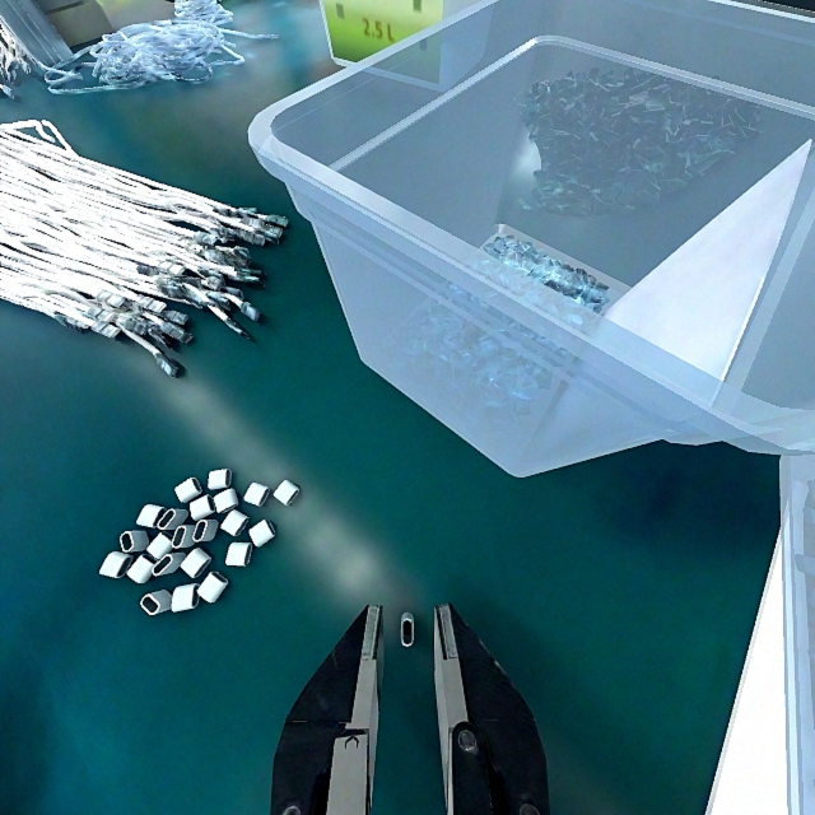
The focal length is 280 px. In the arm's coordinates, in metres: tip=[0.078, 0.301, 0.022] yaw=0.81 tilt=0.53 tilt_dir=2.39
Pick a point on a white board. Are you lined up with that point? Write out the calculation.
White board: pixel (753, 720)
Spot straight below the gripper: (408, 614)
Error right in the picture ≈ 0.151 m
Error up in the picture ≈ -0.038 m
Picture right, in the arm's axes = (cos(yaw), sin(yaw)) = (cos(0.81), sin(0.81)) = (0.689, 0.724)
Picture up, in the arm's axes = (-sin(yaw), cos(yaw)) = (-0.724, 0.689)
Move = error right × picture right + error up × picture up = 0.151 × (0.689, 0.724) + (-0.038) × (-0.724, 0.689) = (0.132, 0.083) m
Target = tip + move = (0.078, 0.301) + (0.132, 0.083) = (0.210, 0.384) m
Distance to move = √(0.132² + 0.083²) = 0.156 m
Lined up (within 0.02 m)? 0.156 ≥ 0.02, so no
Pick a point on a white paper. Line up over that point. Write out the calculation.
White paper: pixel (704, 297)
Spot straight below the gripper: (408, 614)
Error right in the picture ≈ 0.105 m
Error up in the picture ≈ 0.116 m
Picture right, in the arm's axes = (cos(yaw), sin(yaw)) = (cos(0.81), sin(0.81)) = (0.689, 0.724)
Picture up, in the arm's axes = (-sin(yaw), cos(yaw)) = (-0.724, 0.689)
Move = error right × picture right + error up × picture up = 0.105 × (0.689, 0.724) + 0.116 × (-0.724, 0.689) = (-0.012, 0.156) m
Target = tip + move = (0.078, 0.301) + (-0.012, 0.156) = (0.066, 0.457) m
Distance to move = √((-0.012)² + 0.156²) = 0.156 m
Lined up already (within 0.02 m)? 0.156 ≥ 0.02, so no
